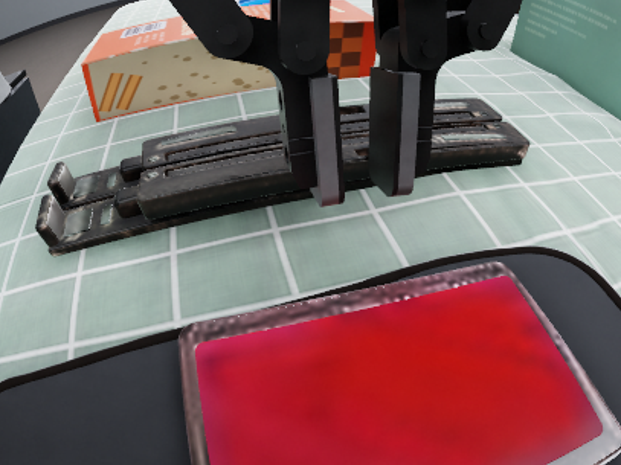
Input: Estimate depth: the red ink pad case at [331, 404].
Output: about 4.2in
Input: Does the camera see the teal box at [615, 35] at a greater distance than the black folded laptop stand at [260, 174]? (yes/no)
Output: yes
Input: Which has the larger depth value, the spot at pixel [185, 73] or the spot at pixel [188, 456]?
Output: the spot at pixel [185, 73]
